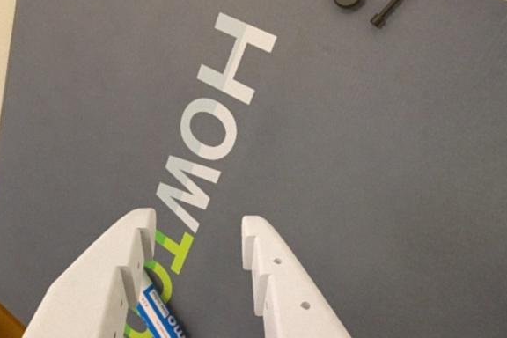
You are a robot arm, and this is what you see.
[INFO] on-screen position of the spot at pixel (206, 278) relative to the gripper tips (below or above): below
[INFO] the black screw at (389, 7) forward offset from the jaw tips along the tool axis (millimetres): 113
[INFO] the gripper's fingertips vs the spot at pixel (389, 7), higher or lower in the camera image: lower
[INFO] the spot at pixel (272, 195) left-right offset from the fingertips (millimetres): right by 40
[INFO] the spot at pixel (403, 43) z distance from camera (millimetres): 174
